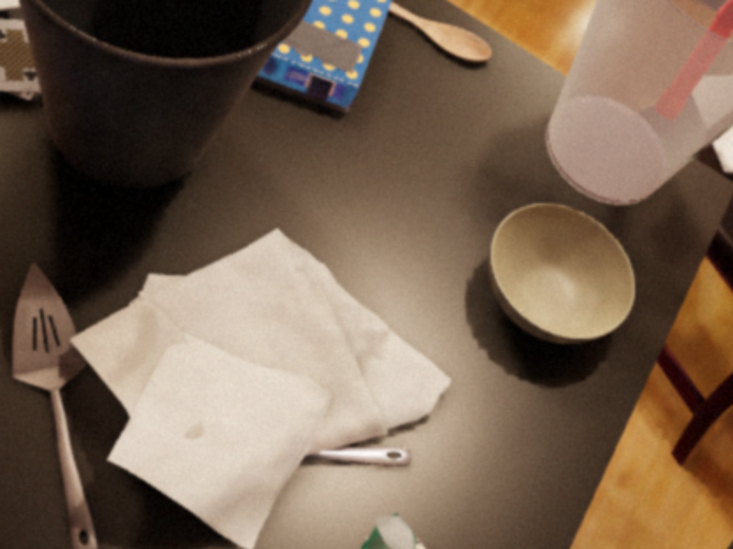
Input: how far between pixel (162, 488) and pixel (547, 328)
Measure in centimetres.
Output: around 45 cm
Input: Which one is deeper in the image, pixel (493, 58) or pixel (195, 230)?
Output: pixel (493, 58)
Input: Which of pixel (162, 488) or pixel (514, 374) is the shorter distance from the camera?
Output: pixel (162, 488)
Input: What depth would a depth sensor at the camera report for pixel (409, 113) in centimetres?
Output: around 140 cm
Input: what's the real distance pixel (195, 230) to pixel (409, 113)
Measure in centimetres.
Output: around 31 cm
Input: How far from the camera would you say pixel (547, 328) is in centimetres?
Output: around 128 cm
